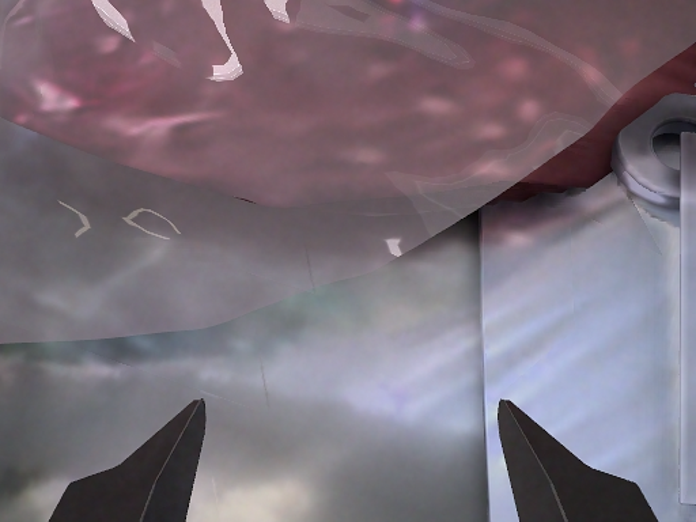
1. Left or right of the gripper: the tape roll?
right
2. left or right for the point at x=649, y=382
right
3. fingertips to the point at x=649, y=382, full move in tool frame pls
right 4.3 inches / down 2.5 inches / forward 4.7 inches
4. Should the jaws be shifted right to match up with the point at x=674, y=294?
yes
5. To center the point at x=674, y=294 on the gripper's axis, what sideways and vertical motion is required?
right 4.8 inches / down 1.4 inches
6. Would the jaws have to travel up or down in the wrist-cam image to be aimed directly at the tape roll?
up
